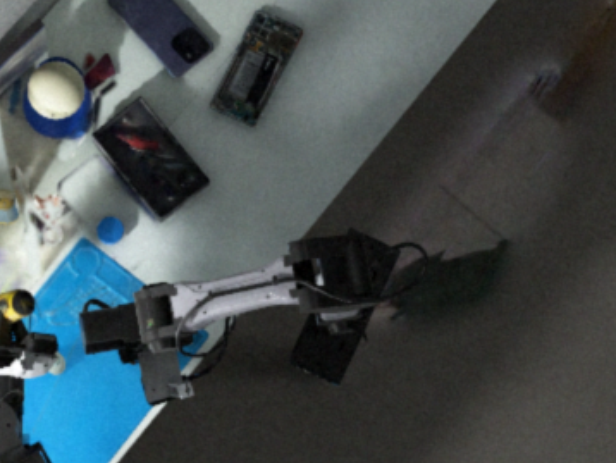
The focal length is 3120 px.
**Question:** distance from camera to the purple phone at (174, 37)?
**Answer:** 4.42 m

**Question:** distance from camera to the yellow tube at (11, 305)?
**Answer:** 4.06 m

**Question:** distance from camera to point (4, 62)?
**Answer:** 4.24 m

**Question:** distance from camera to the black box at (155, 190)?
**Answer:** 4.38 m

**Question:** distance from camera to point (202, 291)?
**Answer:** 3.99 m

**Question:** distance from camera to point (105, 224)?
**Answer:** 4.36 m

**Question:** distance the purple phone at (174, 37) and the black box at (155, 190)
**Answer:** 0.22 m

